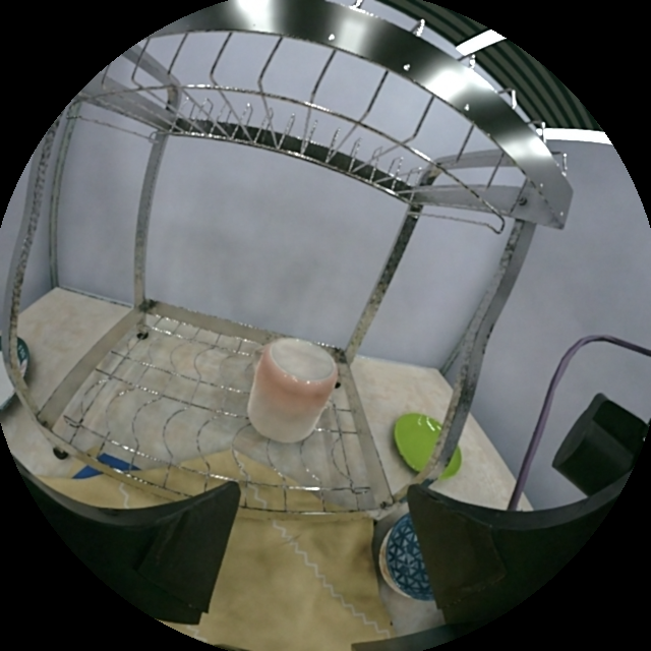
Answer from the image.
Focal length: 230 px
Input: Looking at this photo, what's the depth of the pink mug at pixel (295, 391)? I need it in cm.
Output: 20.1 cm
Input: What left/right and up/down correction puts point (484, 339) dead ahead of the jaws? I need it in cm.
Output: right: 12.9 cm and up: 4.4 cm
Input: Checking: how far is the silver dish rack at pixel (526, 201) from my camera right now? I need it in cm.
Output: 11.0 cm
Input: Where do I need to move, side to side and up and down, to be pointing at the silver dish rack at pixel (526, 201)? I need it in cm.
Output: right: 15.0 cm and up: 15.7 cm
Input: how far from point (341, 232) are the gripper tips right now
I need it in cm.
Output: 45.0 cm
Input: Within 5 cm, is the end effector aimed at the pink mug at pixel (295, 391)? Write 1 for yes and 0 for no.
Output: 1
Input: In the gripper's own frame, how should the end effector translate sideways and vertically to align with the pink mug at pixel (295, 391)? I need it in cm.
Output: left: 2.5 cm and down: 1.5 cm
